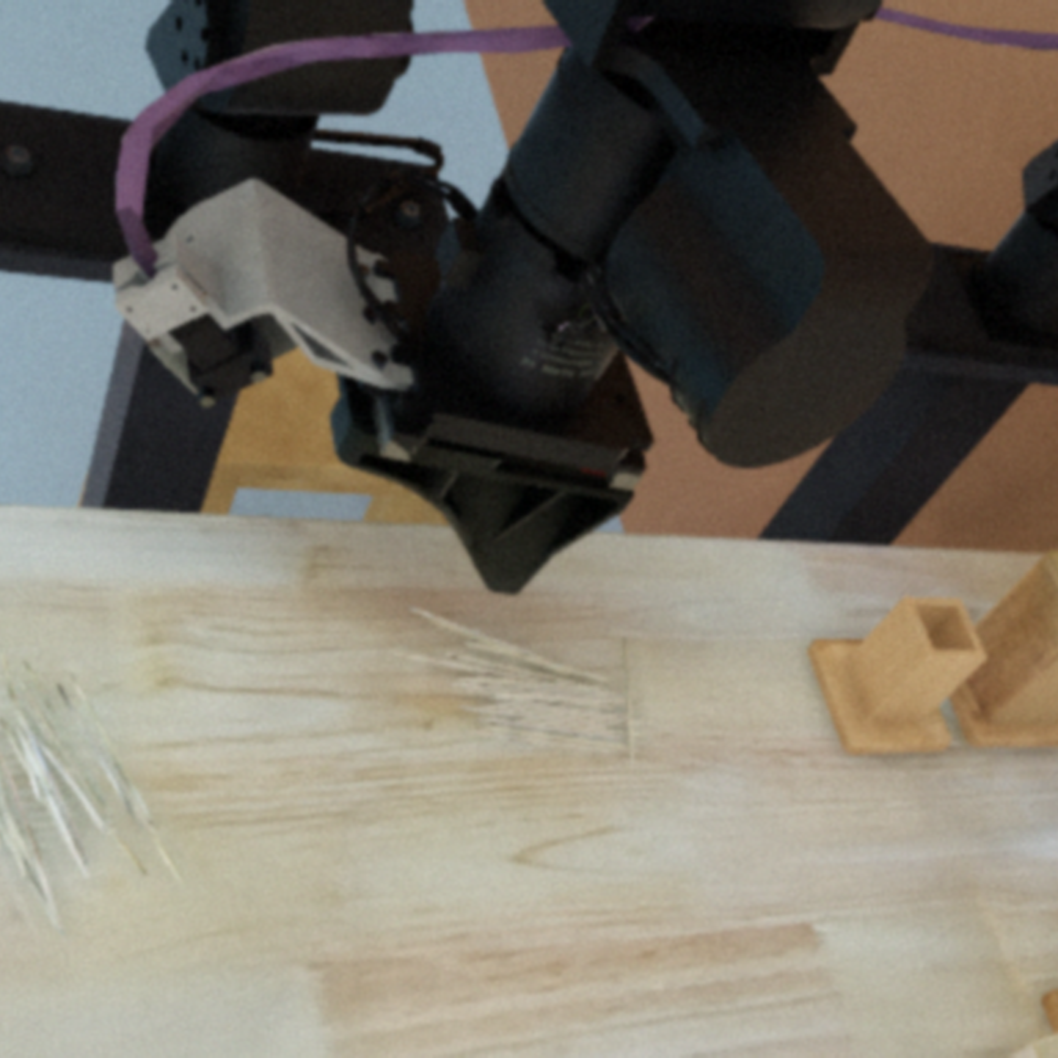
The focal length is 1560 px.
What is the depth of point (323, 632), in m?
0.609
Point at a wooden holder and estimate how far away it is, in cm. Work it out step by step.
Location: (935, 654)
Edges: (829, 708), (982, 651)
Apparent span = sqrt((982 - 829)^2 + (708 - 651)^2) = 163 px
Physical span: about 7.1 cm
Distance = focal length * physical span / apparent span = 1560 * 7.1 / 163 = 68.0 cm
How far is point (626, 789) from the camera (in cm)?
61.7
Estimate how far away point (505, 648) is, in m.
0.634
